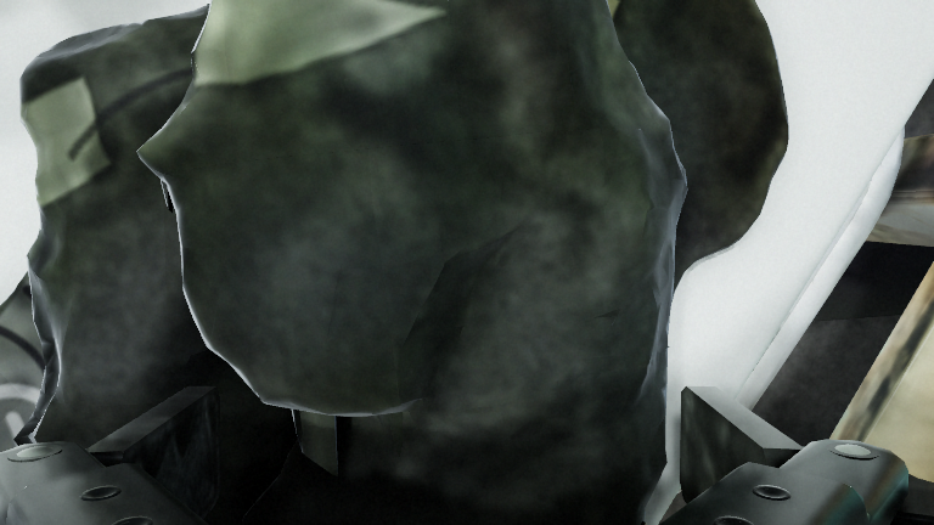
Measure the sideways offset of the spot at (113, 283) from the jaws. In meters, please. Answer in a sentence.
Taken left-right from the claw, the spot at (113, 283) is located 0.073 meters to the left.

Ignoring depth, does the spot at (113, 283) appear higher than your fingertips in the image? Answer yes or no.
Yes.

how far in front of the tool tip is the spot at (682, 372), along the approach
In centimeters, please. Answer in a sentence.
The approach-axis offset between the TCP and the spot at (682, 372) is 5.0 centimeters.

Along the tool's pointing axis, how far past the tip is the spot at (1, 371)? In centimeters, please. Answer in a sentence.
To be level with the spot at (1, 371), the gripper must still advance 4.5 centimeters.

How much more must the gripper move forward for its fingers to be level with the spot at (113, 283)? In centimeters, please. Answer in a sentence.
Ignoring sideways offset, the spot at (113, 283) is ahead of the fingertips along the tool axis by 0.8 centimeters.

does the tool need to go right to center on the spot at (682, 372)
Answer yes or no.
Yes

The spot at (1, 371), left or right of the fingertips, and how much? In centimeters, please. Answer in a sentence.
The horizontal offset in the image from the tool tip to the spot at (1, 371) is 12.2 centimeters to the left.

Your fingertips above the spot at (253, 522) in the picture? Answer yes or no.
Yes.

